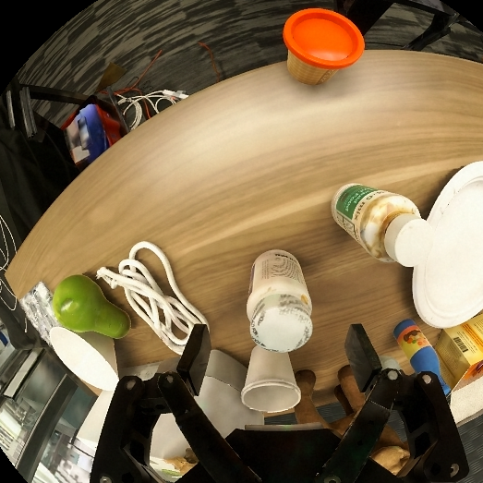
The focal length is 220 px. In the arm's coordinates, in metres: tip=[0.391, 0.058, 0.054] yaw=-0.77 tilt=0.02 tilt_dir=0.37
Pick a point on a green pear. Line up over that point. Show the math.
Green pear: pixel (84, 304)
Spot straight below the gripper: (274, 270)
Gap right in the image: about -0.199 m
Gap up in the image: about -0.017 m
Image right, in the arm's axes = (cos(yaw), sin(yaw)) = (cos(-0.77), sin(-0.77)) = (0.718, -0.696)
Image up, in the arm's axes = (-sin(yaw), cos(yaw)) = (0.696, 0.718)
Move = gap right * image right + gap up * image up = -0.199 * (0.718, -0.696) + (-0.017) * (0.696, 0.718) = (-0.155, 0.126) m
Target = tip + move = (0.391, 0.058) + (-0.155, 0.126) = (0.236, 0.184) m
Length of the move = sqrt((-0.155)^2 + 0.126^2) = 0.200 m
Already lined up (within 0.02 m)? 0.200 >= 0.02, so no
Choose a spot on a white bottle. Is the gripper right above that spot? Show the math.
White bottle: pixel (277, 280)
Spot straight below the gripper: (274, 270)
Gap right in the image: about 0.000 m
Gap up in the image: about 0.021 m, after correcting for the viewing angle (in raw pixels, the point is below the landing spot)
Image right, in the arm's axes = (cos(yaw), sin(yaw)) = (cos(-0.77), sin(-0.77)) = (0.718, -0.696)
Image up, in the arm's axes = (-sin(yaw), cos(yaw)) = (0.696, 0.718)
Move = gap right * image right + gap up * image up = 0.000 * (0.718, -0.696) + 0.021 * (0.696, 0.718) = (0.015, 0.015) m
Target = tip + move = (0.391, 0.058) + (0.015, 0.015) = (0.406, 0.073) m
Length of the move = sqrt(0.015^2 + 0.015^2) = 0.021 m
Lined up (within 0.02 m)? 0.021 >= 0.02, so no
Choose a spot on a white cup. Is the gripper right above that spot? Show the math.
White cup: pixel (274, 377)
Spot straight below the gripper: (274, 270)
Gap right in the image: about -0.001 m
Gap up in the image: about -0.088 m
Image right, in the arm's axes = (cos(yaw), sin(yaw)) = (cos(-0.77), sin(-0.77)) = (0.718, -0.696)
Image up, in the arm's axes = (-sin(yaw), cos(yaw)) = (0.696, 0.718)
Move = gap right * image right + gap up * image up = -0.001 * (0.718, -0.696) + (-0.088) * (0.696, 0.718) = (-0.062, -0.062) m
Target = tip + move = (0.391, 0.058) + (-0.062, -0.062) = (0.329, -0.004) m
Length of the move = sqrt((-0.062)^2 + (-0.062)^2) = 0.088 m
Lined up (within 0.02 m)? 0.088 >= 0.02, so no
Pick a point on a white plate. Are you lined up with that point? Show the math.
White plate: pixel (462, 209)
Spot straight below the gripper: (274, 270)
Gap right in the image: about 0.210 m
Gap up in the image: about 0.075 m
Image right, in the arm's axes = (cos(yaw), sin(yaw)) = (cos(-0.77), sin(-0.77)) = (0.718, -0.696)
Image up, in the arm's axes = (-sin(yaw), cos(yaw)) = (0.696, 0.718)
Move = gap right * image right + gap up * image up = 0.210 * (0.718, -0.696) + 0.075 * (0.696, 0.718) = (0.203, -0.092) m
Target = tip + move = (0.391, 0.058) + (0.203, -0.092) = (0.594, -0.034) m
Length of the move = sqrt(0.203^2 + (-0.092)^2) = 0.223 m
Lined up (within 0.02 m)? 0.223 >= 0.02, so no
